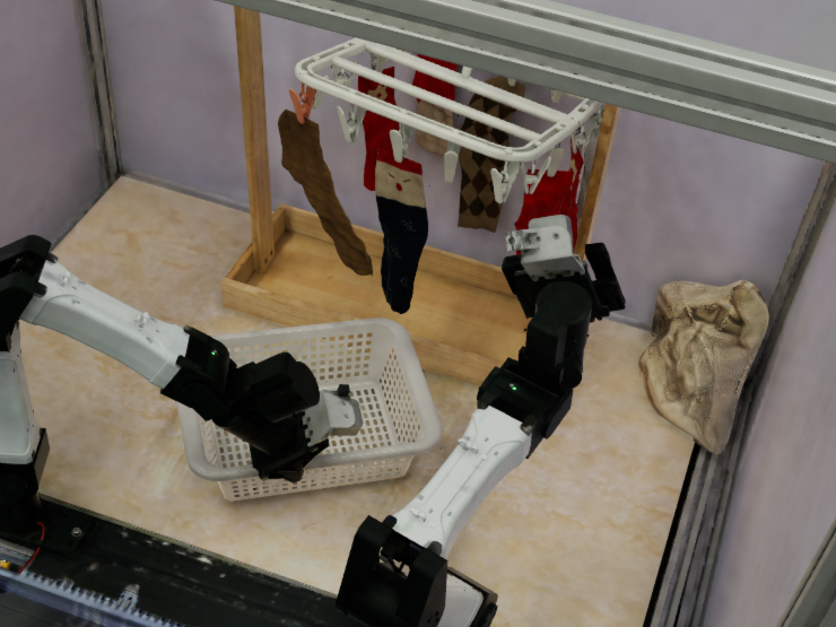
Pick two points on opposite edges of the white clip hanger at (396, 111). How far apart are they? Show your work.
True span ~ 33.9 cm
Opposite edges: (301, 87), (562, 155)
Span in pixels = sqrt((562 - 301)**2 + (155 - 87)**2) = 270 px
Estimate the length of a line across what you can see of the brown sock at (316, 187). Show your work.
True span ~ 22.3 cm
Opposite edges: (286, 109), (348, 267)
Span in pixels = sqrt((348 - 286)**2 + (267 - 109)**2) = 170 px
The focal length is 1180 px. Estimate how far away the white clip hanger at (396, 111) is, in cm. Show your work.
Depth = focal length * true span / span in pixels = 1180 * 33.9 / 270 = 148.2 cm
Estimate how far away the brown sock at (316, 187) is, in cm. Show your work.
Depth = focal length * true span / span in pixels = 1180 * 22.3 / 170 = 154.8 cm
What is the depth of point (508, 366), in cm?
125.4
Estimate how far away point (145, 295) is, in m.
1.921
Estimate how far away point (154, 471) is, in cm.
168.0
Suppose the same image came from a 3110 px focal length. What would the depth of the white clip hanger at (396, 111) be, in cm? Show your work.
Depth = focal length * true span / span in pixels = 3110 * 33.9 / 270 = 390.5 cm
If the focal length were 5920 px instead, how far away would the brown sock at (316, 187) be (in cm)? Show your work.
Depth = focal length * true span / span in pixels = 5920 * 22.3 / 170 = 776.6 cm
